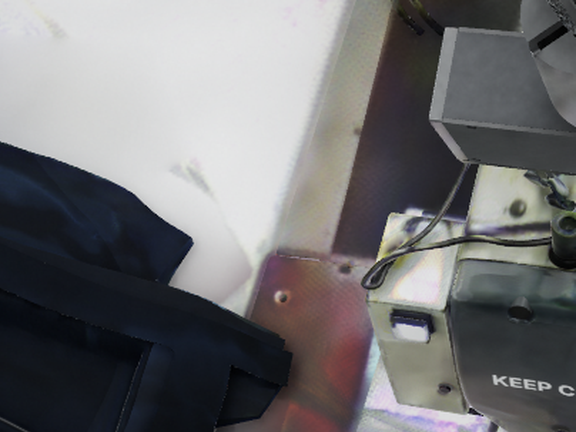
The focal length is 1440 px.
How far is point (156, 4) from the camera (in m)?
1.44
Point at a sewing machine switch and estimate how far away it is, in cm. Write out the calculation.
Location: (414, 334)
Opposite edges: (390, 327), (428, 333)
Size in pixels = sqrt((428 - 390)**2 + (333 - 327)**2) = 38 px
Actual size ~ 2.3 cm
Depth = focal length * actual size / size in pixels = 1440 * 2.3 / 38 = 87.2 cm
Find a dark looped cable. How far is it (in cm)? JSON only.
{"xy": [389, 258], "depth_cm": 86.3}
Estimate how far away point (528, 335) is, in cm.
84.5
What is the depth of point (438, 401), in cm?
96.5
